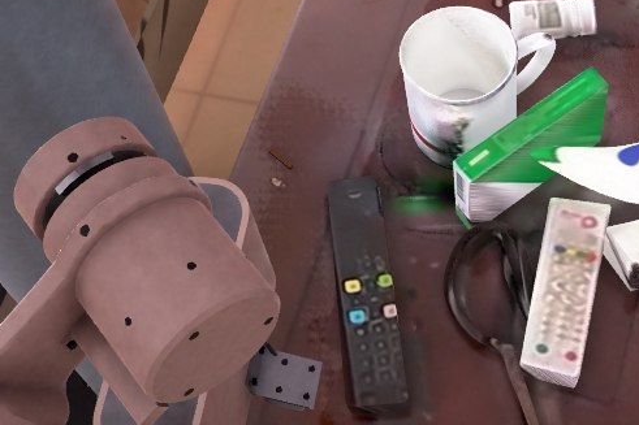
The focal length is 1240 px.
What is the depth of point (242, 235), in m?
0.64
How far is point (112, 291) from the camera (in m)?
0.45
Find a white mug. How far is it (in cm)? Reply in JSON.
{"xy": [466, 53], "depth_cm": 92.7}
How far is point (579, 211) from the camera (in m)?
0.88
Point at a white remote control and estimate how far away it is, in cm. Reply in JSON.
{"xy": [570, 270], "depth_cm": 85.0}
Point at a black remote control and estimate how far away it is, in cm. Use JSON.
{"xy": [361, 342], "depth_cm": 84.1}
